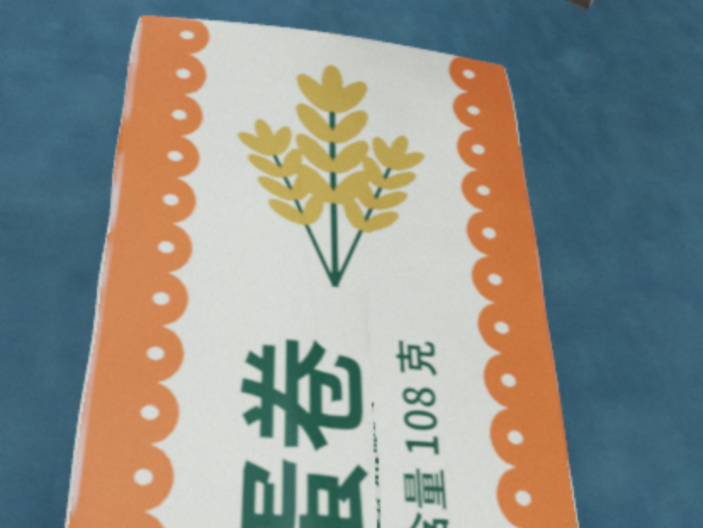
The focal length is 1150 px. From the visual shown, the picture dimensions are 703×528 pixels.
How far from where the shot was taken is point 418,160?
9.84 inches

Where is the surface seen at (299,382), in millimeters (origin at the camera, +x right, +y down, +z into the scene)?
(-9, 21, 207)

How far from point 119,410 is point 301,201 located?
6.2 centimetres

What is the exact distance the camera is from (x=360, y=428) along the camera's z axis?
0.204 metres

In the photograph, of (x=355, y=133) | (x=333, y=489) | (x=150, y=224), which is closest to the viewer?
(x=333, y=489)

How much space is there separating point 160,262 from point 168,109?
4.2cm

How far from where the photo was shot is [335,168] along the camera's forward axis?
0.244 metres

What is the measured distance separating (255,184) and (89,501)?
7.8 cm

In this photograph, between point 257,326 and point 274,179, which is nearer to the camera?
point 257,326

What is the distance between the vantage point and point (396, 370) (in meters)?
0.212

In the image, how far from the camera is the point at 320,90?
0.257m

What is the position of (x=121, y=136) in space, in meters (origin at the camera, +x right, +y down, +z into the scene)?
(-0.047, -0.026, 0.237)

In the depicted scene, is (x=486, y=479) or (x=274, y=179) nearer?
(x=486, y=479)

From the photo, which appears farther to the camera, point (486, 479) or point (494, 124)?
point (494, 124)

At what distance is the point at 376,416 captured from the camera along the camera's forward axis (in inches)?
8.09

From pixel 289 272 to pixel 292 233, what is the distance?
0.41 inches

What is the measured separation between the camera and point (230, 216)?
0.229 metres

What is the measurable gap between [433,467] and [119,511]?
0.054 m

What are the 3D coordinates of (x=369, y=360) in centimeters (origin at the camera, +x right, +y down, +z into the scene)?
(0.3, 1.8, 21.4)

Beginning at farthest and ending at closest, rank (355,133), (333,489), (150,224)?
(355,133)
(150,224)
(333,489)

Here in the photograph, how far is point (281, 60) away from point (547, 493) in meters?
0.116

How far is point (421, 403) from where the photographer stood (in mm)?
209

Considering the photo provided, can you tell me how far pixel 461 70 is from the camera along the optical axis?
0.886 feet
